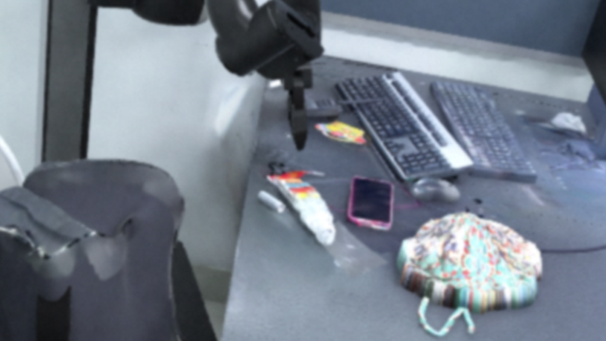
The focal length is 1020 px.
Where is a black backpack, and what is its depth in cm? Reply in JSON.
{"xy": [57, 282], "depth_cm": 156.0}
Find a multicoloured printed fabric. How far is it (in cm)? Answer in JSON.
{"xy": [466, 253], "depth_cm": 171.7}
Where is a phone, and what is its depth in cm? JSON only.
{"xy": [367, 207], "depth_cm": 191.4}
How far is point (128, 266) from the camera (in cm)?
169.3
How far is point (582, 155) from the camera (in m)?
2.286
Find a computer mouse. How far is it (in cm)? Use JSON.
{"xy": [423, 184], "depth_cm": 199.0}
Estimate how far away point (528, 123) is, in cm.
240.1
